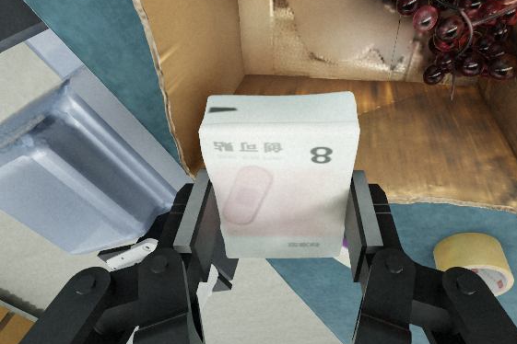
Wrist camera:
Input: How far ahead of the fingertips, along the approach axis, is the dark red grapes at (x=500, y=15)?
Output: 159 mm
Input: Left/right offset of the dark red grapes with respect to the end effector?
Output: right 154 mm
